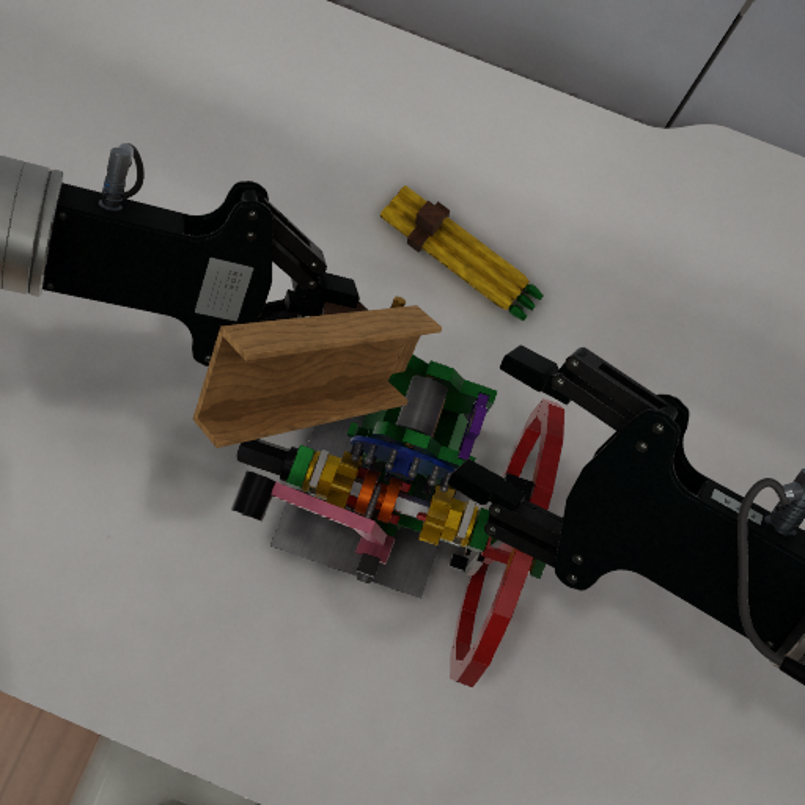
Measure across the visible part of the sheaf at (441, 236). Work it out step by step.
True size ≈ 12.2 cm
Edge pixels: (391, 199), (518, 294)
Size in pixels = √((518 − 391)² + (294 − 199)²) = 159 px
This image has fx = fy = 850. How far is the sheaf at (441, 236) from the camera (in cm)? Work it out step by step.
Depth = focal length × true size ÷ size in pixels = 850 × 12.2 ÷ 159 = 65.2 cm
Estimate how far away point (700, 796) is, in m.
0.581
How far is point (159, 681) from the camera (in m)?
0.582
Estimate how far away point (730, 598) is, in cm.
33.4
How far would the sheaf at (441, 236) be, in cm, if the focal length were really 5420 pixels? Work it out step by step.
Depth = focal length × true size ÷ size in pixels = 5420 × 12.2 ÷ 159 = 415.9 cm
